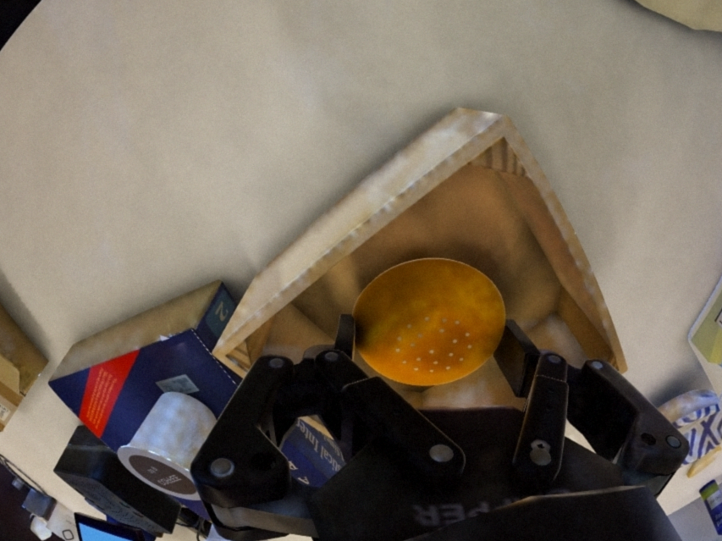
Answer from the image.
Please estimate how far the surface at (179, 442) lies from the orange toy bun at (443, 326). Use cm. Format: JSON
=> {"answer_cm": 13.5}
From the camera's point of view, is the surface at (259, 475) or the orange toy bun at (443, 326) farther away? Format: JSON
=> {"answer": "orange toy bun at (443, 326)"}
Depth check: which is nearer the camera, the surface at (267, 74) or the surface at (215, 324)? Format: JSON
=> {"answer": "surface at (267, 74)"}
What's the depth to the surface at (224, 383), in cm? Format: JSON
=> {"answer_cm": 16.0}
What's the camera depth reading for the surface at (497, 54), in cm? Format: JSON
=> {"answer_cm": 12.4}
